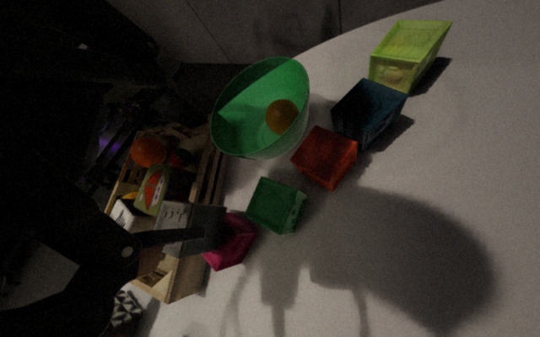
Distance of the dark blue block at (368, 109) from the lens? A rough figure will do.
around 0.18 m
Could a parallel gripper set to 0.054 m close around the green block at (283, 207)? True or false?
false
